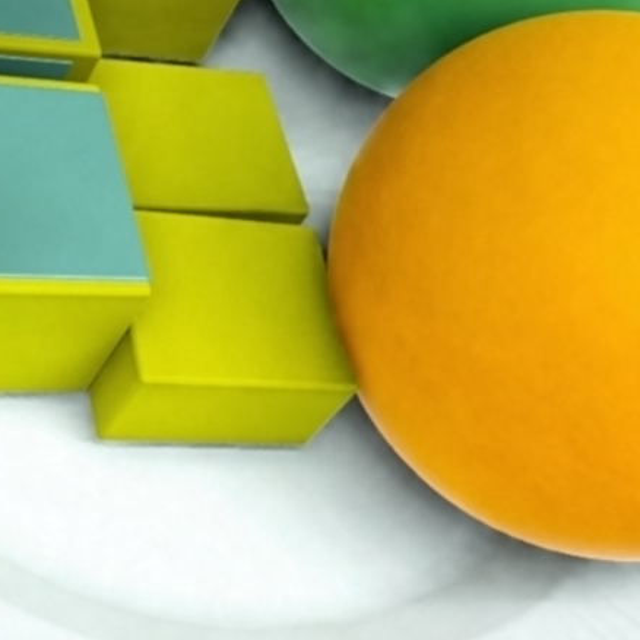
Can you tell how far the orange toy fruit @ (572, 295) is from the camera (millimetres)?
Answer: It's about 173 millimetres away.
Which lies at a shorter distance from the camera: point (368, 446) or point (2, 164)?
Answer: Should be point (2, 164).
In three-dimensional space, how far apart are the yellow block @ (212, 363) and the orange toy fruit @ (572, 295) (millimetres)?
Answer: That's roughly 46 millimetres.
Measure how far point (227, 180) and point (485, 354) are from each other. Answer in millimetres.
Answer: roughly 55 millimetres
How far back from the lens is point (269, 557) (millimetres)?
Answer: Roughly 198 millimetres.
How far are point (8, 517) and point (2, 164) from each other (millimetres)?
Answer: 45 millimetres
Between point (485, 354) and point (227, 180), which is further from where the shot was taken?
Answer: I think point (227, 180).
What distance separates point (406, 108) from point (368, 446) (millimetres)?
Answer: About 51 millimetres, straight-line.
